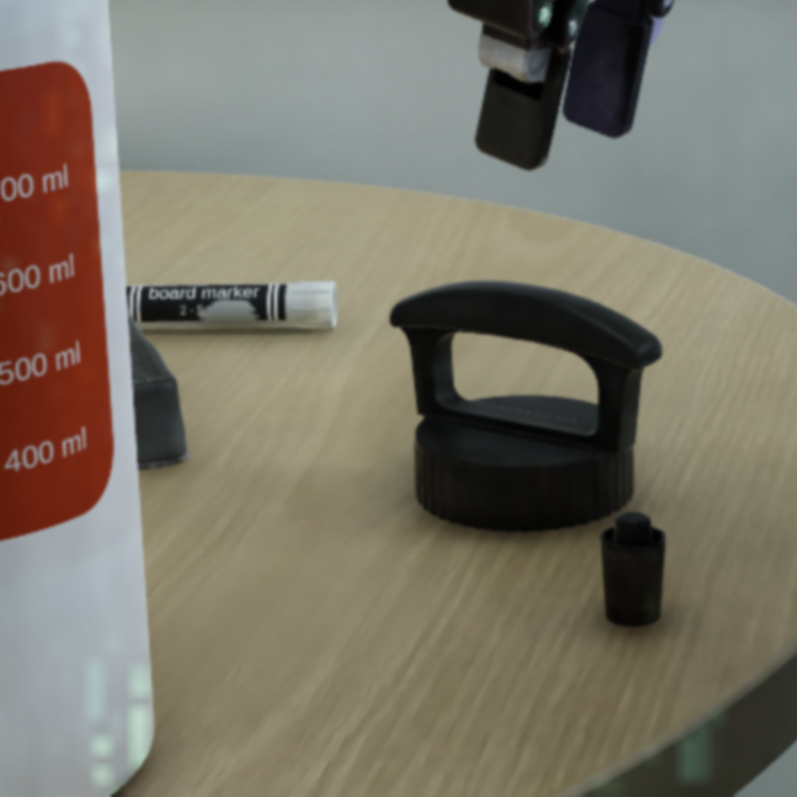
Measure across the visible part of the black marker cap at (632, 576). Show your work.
Actual size ≈ 3.0 cm
Edges: (632, 512), (632, 625)
Size in the image = 625 − 512 = 113 px
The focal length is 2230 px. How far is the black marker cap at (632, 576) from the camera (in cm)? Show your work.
Depth = focal length × actual size ÷ size in the image = 2230 × 3.0 ÷ 113 = 59.2 cm
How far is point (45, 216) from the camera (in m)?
0.471
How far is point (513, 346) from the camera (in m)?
0.851
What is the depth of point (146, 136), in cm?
116.2
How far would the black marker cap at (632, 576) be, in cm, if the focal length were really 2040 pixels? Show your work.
Depth = focal length × actual size ÷ size in the image = 2040 × 3.0 ÷ 113 = 54.2 cm
